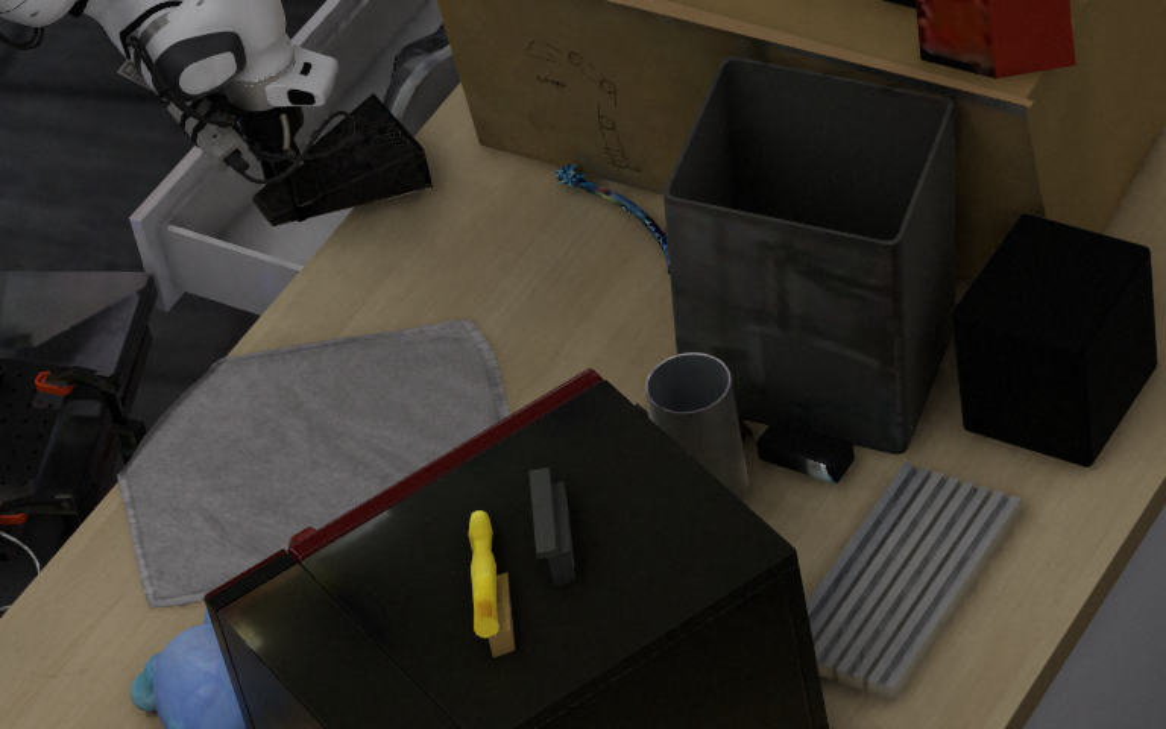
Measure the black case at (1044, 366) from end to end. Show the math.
Real size ≈ 24.5 cm
Edge pixels: (1020, 447), (1087, 229)
Size in pixels = sqrt((1087 - 1020)^2 + (447 - 229)^2) = 228 px
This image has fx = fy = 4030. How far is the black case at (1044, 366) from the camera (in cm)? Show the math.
Distance from the camera = focal length * real size / size in pixels = 4030 * 24.5 / 228 = 433.0 cm
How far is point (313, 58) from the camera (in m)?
4.616
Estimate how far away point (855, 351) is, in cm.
427.2
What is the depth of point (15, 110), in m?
6.473
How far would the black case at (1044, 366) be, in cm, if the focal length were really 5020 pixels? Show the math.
Distance from the camera = focal length * real size / size in pixels = 5020 * 24.5 / 228 = 539.4 cm
